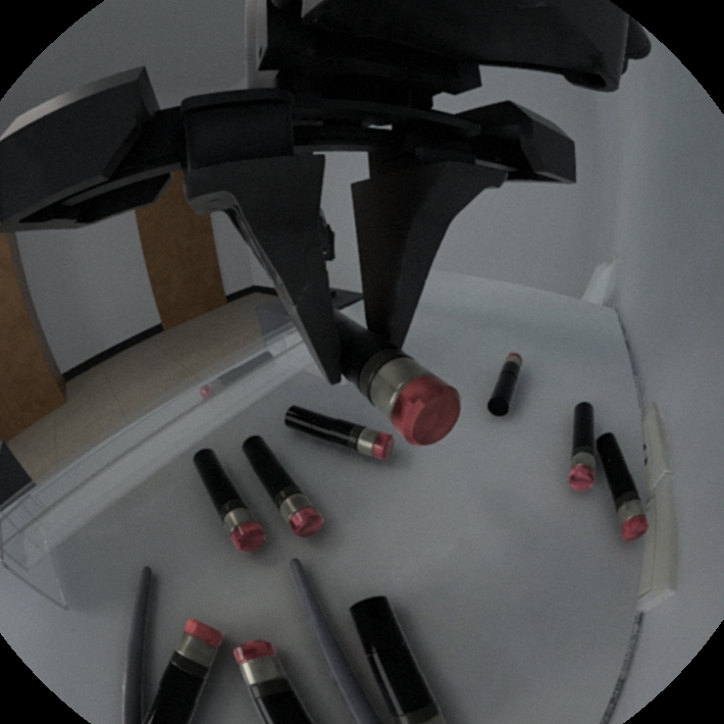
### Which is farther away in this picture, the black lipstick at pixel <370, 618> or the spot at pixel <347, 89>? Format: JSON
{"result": "black lipstick at pixel <370, 618>"}

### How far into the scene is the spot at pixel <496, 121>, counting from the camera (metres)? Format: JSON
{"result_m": 0.080}

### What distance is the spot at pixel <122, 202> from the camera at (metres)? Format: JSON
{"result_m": 0.072}

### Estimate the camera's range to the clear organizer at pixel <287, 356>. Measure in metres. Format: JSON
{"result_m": 0.207}

